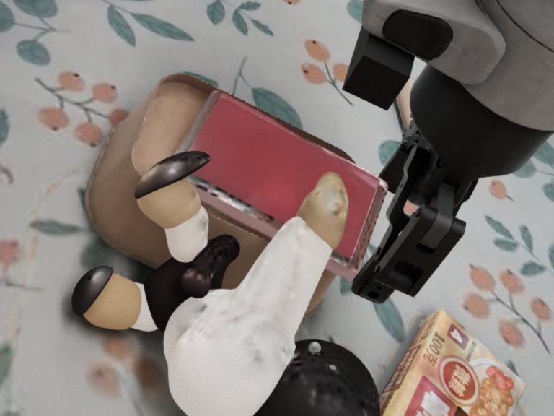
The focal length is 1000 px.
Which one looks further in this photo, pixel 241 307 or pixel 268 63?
pixel 268 63

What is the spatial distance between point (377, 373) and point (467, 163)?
7.49 inches

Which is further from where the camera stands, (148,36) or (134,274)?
(148,36)

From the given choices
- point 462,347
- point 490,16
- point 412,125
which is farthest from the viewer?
point 462,347

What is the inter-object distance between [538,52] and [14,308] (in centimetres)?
31.3

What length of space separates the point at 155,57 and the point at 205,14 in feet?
0.24

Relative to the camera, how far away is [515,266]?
0.77 m

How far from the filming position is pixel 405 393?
24.54 inches

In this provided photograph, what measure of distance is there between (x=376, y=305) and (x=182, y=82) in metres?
0.20

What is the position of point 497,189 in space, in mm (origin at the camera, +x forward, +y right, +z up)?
(811, 180, 15)

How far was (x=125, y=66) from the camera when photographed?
699 mm

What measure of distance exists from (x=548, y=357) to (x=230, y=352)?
30.8cm

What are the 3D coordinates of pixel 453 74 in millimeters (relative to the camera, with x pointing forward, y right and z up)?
(478, 85, 64)

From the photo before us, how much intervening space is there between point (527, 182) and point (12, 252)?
44.8cm

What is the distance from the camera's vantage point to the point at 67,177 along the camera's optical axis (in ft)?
2.05

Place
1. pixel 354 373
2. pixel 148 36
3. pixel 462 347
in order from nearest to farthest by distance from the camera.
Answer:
pixel 354 373, pixel 462 347, pixel 148 36

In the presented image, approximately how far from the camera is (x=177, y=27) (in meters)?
0.74

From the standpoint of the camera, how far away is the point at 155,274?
57.2cm

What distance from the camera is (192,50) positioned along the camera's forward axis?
2.421ft

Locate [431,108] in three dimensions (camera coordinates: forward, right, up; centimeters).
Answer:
(51.3, 8.0, 5.1)

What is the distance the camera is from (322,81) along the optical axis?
2.579 ft

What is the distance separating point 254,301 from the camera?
0.54m

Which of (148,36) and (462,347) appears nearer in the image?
(462,347)
